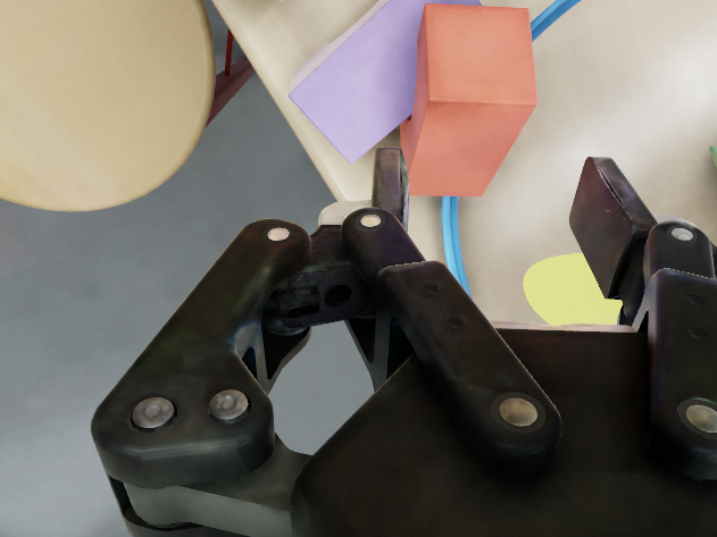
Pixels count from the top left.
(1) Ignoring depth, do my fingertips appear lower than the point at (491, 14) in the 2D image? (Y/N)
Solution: Y
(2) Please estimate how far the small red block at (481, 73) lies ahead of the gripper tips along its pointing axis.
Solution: around 4.6 cm
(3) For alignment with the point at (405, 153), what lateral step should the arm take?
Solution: 2.0 cm left
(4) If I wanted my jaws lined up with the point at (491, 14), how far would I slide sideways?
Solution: 0.7 cm right
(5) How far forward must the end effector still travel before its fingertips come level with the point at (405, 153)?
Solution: around 8.3 cm
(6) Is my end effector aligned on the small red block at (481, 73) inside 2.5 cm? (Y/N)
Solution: Y
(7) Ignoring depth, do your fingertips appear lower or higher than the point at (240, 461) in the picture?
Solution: higher
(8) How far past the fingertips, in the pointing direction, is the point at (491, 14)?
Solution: around 6.5 cm
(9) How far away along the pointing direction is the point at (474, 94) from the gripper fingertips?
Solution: around 3.9 cm
